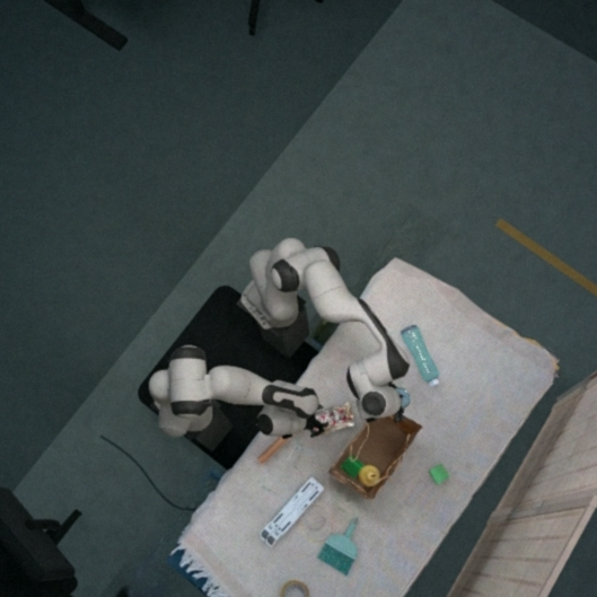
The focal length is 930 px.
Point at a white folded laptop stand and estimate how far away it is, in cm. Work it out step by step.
Pixel: (293, 505)
Endpoints: (265, 540), (318, 483)
Span in the image = √((318 - 265)² + (540 - 483)²) = 78 px
True span ≈ 27.7 cm
Depth = focal length × true span / span in the image = 930 × 27.7 / 78 = 330.3 cm
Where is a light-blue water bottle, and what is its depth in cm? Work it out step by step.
Pixel: (411, 336)
Endpoints: (407, 327), (433, 379)
Span in the image = √((433 - 407)² + (379 - 327)²) = 58 px
True span ≈ 20.9 cm
Depth = focal length × true span / span in the image = 930 × 20.9 / 58 = 335.1 cm
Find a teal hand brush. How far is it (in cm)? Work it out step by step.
Pixel: (342, 545)
Endpoints: (331, 566), (357, 518)
Span in the image = √((357 - 331)² + (566 - 518)²) = 55 px
True span ≈ 19.0 cm
Depth = focal length × true span / span in the image = 930 × 19.0 / 55 = 321.3 cm
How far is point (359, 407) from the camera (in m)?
2.754
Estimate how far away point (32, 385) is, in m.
4.264
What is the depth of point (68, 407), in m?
4.222
